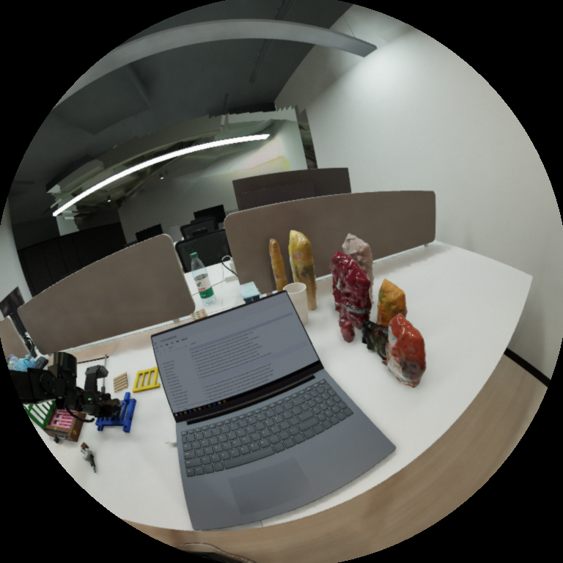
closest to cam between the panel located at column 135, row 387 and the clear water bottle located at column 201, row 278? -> The panel.
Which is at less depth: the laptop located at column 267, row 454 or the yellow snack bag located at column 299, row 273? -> The laptop.
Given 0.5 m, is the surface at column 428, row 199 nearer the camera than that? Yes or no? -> No.
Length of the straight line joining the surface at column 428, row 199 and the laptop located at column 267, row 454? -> Approximately 1.324 m.
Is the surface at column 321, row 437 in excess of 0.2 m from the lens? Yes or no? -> Yes.
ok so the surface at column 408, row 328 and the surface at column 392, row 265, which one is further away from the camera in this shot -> The surface at column 392, row 265.
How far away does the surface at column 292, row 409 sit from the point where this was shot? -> Approximately 0.318 m.
